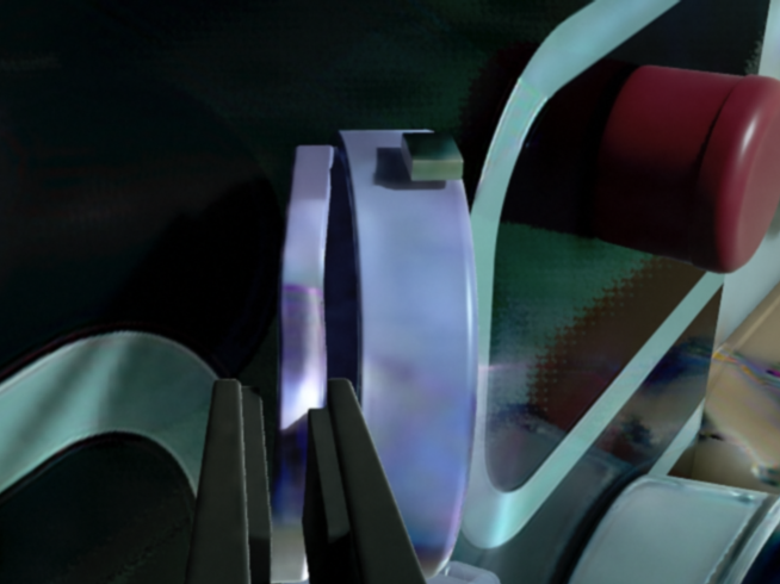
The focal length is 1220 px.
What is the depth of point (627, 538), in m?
0.55
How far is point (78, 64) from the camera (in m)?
0.22
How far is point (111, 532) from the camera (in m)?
0.26
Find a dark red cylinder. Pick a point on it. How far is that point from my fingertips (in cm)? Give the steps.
Where the fingertips would meet: pixel (280, 447), depth ≈ 19.3 cm
Dark red cylinder: pixel (694, 169), depth ≈ 40.7 cm
Ahead = object depth − fingertip depth = 40.7 − 19.3 = 21.4 cm
Right of the fingertips ≈ 15.0 cm
Down from the fingertips ≈ -7.4 cm
Total distance = √(ahead² + right² + down²) = √(21.4² + 15.0² + (-7.4)²) = 27.2 cm
